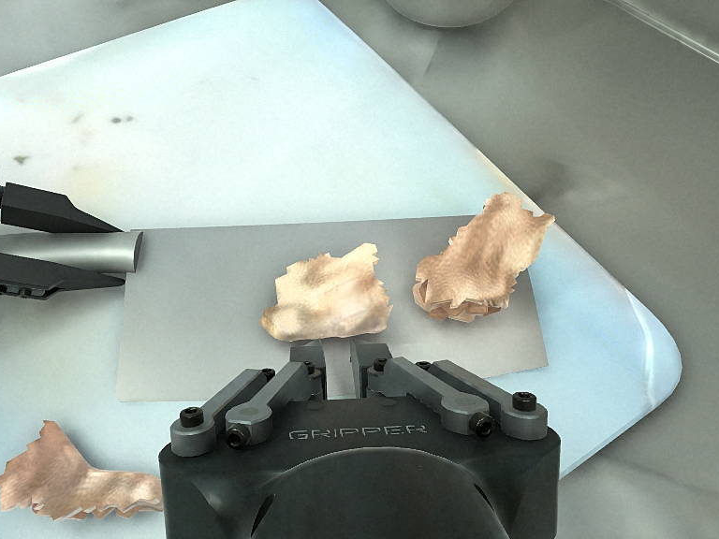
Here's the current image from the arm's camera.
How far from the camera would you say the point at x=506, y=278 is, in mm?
230 mm
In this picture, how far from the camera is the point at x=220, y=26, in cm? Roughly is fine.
40 cm
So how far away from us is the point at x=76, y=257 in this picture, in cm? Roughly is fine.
25 cm
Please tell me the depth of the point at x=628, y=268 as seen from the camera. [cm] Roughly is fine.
30 cm
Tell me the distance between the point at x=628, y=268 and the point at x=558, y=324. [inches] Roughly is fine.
3 in
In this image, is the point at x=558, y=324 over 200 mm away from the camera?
yes
